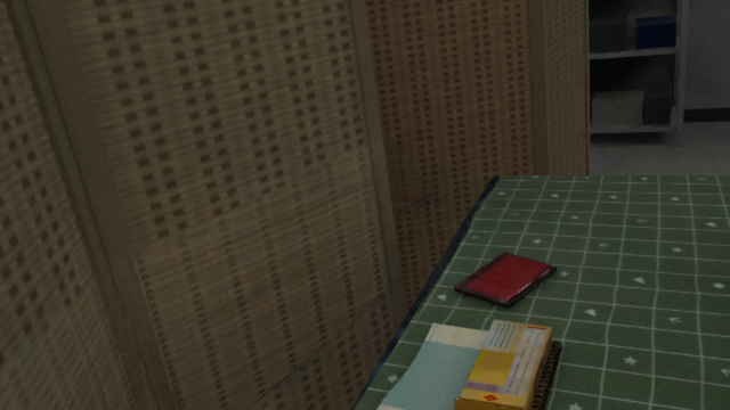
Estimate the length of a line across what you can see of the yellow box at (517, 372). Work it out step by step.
Real size ≈ 6.9 cm
Opposite edges: (476, 359), (540, 380)
Size in pixels = √((540 − 476)² + (380 − 359)²) = 67 px
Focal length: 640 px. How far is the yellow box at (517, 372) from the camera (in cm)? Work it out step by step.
Distance from the camera = focal length × real size / size in pixels = 640 × 6.9 / 67 = 65.9 cm
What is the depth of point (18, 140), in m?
0.551
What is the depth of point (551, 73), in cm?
148.1
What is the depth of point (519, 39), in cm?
138.3
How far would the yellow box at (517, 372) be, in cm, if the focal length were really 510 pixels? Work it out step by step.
Distance from the camera = focal length × real size / size in pixels = 510 × 6.9 / 67 = 52.5 cm
